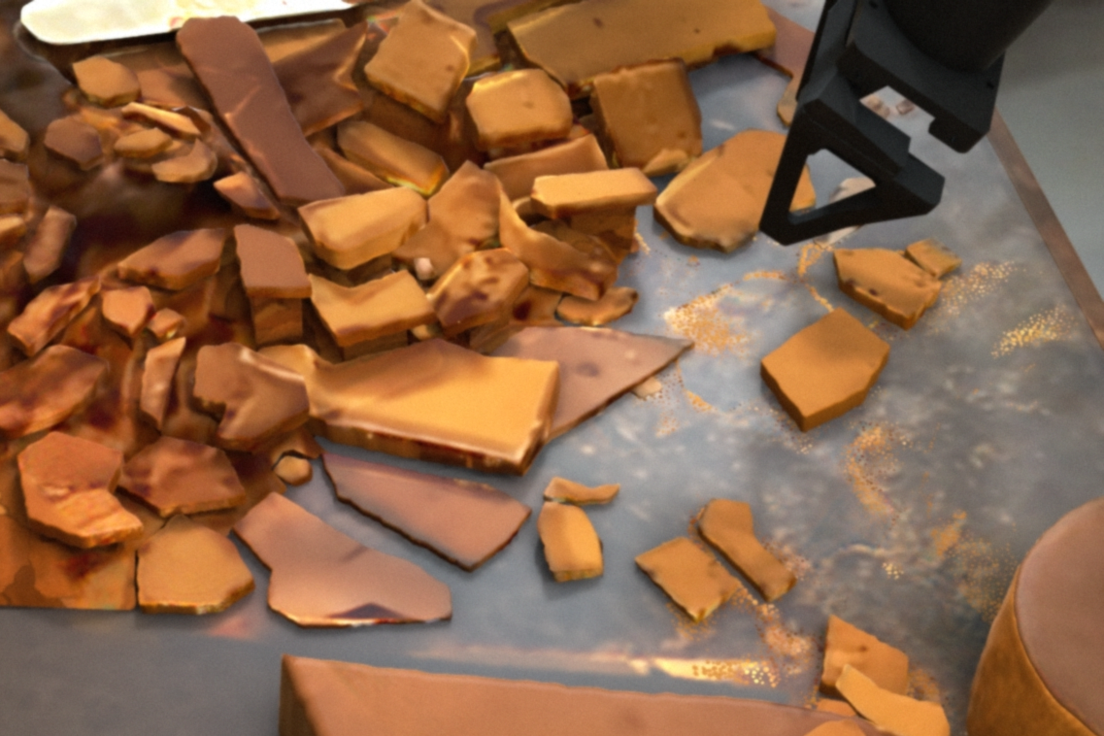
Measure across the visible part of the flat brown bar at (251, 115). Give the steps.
Physical size ≈ 3.0 cm
Edges: (226, 130), (286, 96)
Size in pixels = √((286 − 226)² + (130 − 96)²) = 69 px
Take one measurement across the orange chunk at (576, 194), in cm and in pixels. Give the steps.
Physical size ≈ 5.4 cm
Edges: (530, 199), (655, 187)
Size in pixels = √((655 − 530)² + (199 − 187)²) = 126 px
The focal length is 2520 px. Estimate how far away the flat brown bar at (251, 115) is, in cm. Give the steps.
Depth = focal length × physical size / size in pixels = 2520 × 3.0 / 69 = 109.6 cm
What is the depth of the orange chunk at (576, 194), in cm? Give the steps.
Depth = focal length × physical size / size in pixels = 2520 × 5.4 / 126 = 108.0 cm
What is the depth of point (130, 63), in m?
1.106
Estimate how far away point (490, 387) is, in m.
1.037
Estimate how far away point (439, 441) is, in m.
1.024
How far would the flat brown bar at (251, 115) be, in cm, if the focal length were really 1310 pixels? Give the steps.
Depth = focal length × physical size / size in pixels = 1310 × 3.0 / 69 = 57.0 cm
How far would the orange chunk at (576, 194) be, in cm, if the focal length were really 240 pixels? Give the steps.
Depth = focal length × physical size / size in pixels = 240 × 5.4 / 126 = 10.3 cm
